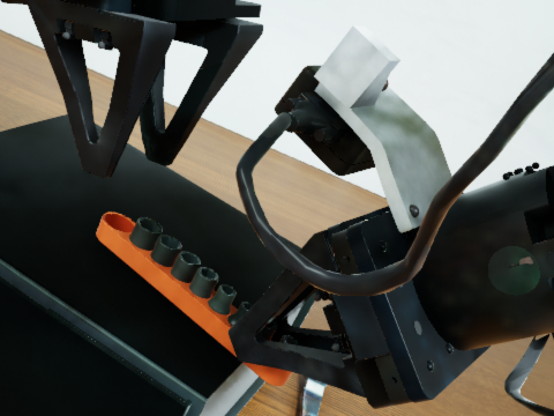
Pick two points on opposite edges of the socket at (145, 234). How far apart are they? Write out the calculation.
Real size ≈ 1.7 cm
Endpoints: (138, 248), (153, 219)
Apparent size = √((153 − 138)² + (248 − 219)²) = 33 px
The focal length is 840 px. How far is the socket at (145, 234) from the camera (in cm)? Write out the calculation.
Distance from the camera = focal length × real size / apparent size = 840 × 1.7 / 33 = 43.3 cm
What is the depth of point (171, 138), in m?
0.409
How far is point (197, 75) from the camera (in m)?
0.394
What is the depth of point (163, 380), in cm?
36.8
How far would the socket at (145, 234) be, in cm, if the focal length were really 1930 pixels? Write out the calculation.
Distance from the camera = focal length × real size / apparent size = 1930 × 1.7 / 33 = 99.4 cm
